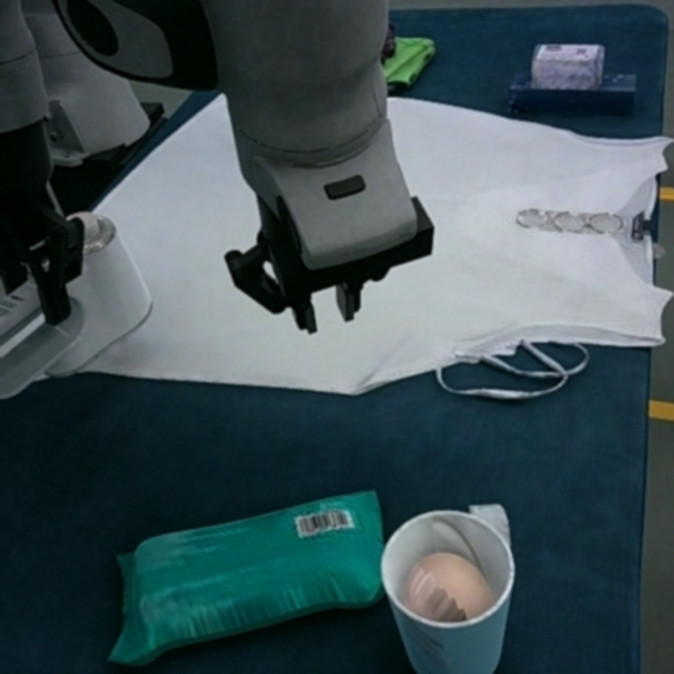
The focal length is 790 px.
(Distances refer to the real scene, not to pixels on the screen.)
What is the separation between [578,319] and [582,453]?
161mm

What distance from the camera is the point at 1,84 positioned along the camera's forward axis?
21.34 inches

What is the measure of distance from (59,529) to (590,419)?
0.449 m

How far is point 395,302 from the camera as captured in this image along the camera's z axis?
80.4 cm

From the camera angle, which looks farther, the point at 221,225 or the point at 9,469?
the point at 221,225

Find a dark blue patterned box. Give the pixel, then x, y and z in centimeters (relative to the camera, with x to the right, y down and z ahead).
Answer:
[622, 91], at (35.9, -30.9, 99.7)

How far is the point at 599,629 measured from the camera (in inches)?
20.83

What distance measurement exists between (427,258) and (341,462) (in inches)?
11.11

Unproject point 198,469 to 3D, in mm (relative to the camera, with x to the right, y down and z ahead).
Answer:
(-119, 114, 681)

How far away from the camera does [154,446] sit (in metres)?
0.707

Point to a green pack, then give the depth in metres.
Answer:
(240, 560), 0.563 metres

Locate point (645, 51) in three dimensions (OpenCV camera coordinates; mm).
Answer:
(446, -412, 1145)

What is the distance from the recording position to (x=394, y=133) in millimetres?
1065

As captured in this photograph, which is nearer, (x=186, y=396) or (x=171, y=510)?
(x=171, y=510)

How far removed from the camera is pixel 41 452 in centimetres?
72.1

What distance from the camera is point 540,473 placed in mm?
629

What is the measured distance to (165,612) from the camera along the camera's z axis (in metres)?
0.547

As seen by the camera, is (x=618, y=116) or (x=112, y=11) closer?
(x=112, y=11)
